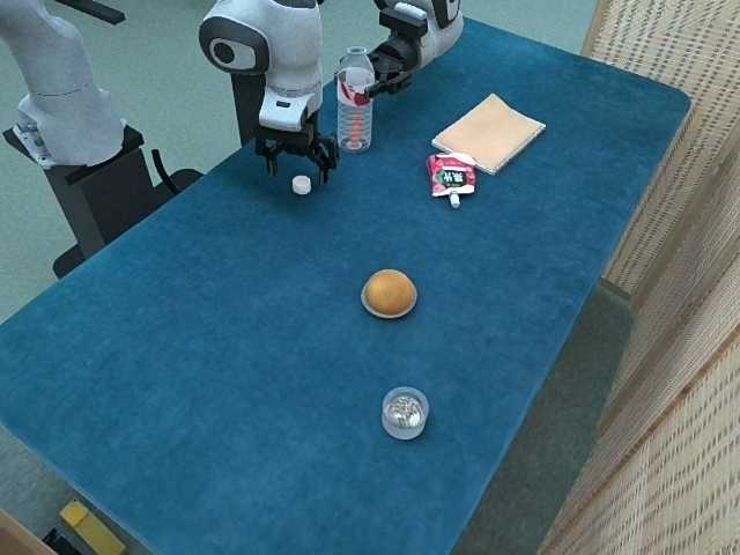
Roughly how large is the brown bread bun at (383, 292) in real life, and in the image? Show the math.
Real span: about 7.4 cm
Edge pixels: (365, 292), (413, 292)
Span in the image = 413 - 365 = 48 px
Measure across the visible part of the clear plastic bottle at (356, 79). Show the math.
Real span: about 21.6 cm
Edge pixels: (356, 36), (356, 152)
Span in the image = 152 - 36 = 116 px
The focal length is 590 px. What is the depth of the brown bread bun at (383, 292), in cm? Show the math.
Depth = focal length * real span / span in the image = 590 * 7.4 / 48 = 91.0 cm
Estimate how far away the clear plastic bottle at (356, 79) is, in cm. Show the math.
Depth = focal length * real span / span in the image = 590 * 21.6 / 116 = 109.9 cm
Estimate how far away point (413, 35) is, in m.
1.106
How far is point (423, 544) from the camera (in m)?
0.699
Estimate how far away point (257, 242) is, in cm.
100.9
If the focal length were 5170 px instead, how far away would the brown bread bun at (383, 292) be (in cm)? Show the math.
Depth = focal length * real span / span in the image = 5170 * 7.4 / 48 = 797.0 cm
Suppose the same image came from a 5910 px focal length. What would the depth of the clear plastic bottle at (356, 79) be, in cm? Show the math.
Depth = focal length * real span / span in the image = 5910 * 21.6 / 116 = 1100.5 cm
